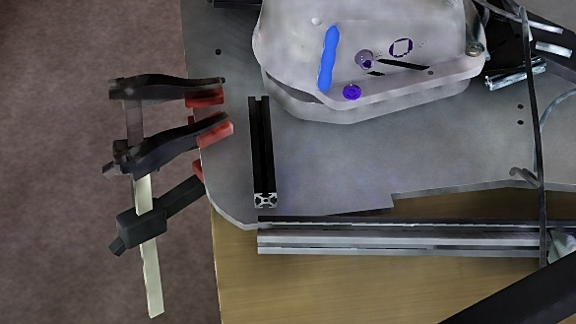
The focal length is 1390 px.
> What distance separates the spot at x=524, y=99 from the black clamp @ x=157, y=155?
0.36 metres
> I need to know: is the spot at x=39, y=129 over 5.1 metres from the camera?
no
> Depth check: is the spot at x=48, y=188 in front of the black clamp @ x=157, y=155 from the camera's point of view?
no
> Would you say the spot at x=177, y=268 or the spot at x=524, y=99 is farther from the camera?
the spot at x=177, y=268
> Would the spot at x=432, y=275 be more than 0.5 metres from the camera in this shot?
yes
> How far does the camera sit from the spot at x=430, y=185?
1.27 metres
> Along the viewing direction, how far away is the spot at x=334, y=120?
1.32 metres
